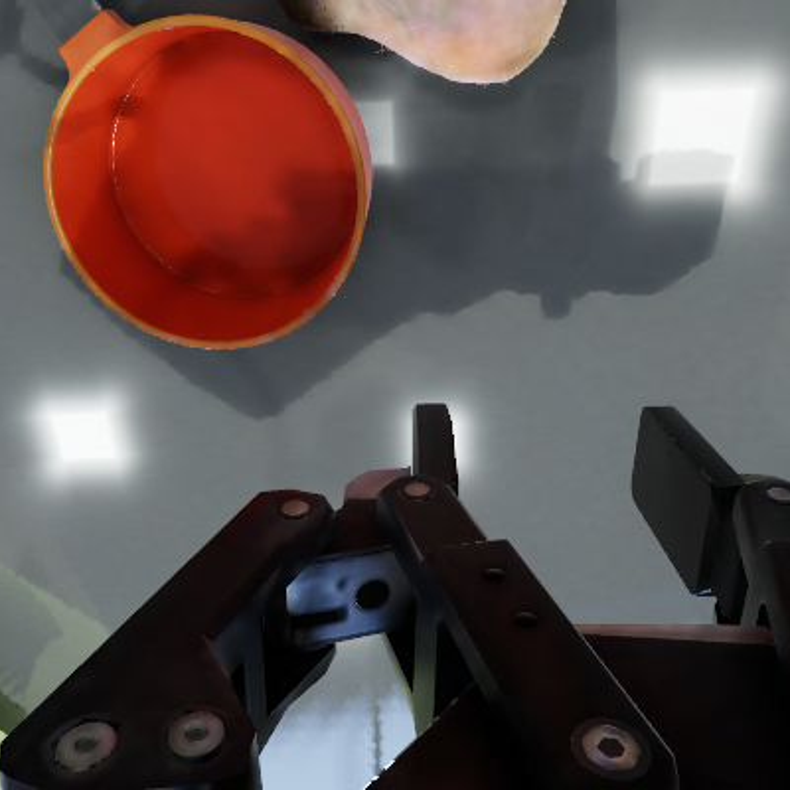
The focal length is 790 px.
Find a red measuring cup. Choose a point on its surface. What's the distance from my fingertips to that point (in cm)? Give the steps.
Where the fingertips would meet: pixel (540, 443), depth ~ 17.0 cm
Red measuring cup: pixel (162, 182), depth ~ 20.8 cm
Forward = object depth - fingertip depth = 20.8 - 17.0 = 3.8 cm
Right of the fingertips ~ -9.2 cm
Down from the fingertips ~ -6.6 cm
Straight-line distance = sqrt(forward**2 + right**2 + down**2) = sqrt(3.8**2 + (-9.2)**2 + (-6.6)**2) = 11.9 cm
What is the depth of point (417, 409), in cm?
15.9
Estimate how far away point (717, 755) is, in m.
0.077
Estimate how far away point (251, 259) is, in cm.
21.4
